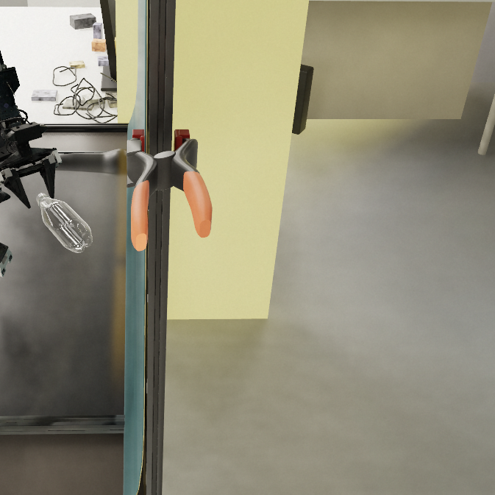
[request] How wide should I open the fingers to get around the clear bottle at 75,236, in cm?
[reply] About 6 centimeters, judging by the image.
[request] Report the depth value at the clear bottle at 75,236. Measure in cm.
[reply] Roughly 142 centimeters from the viewpoint.
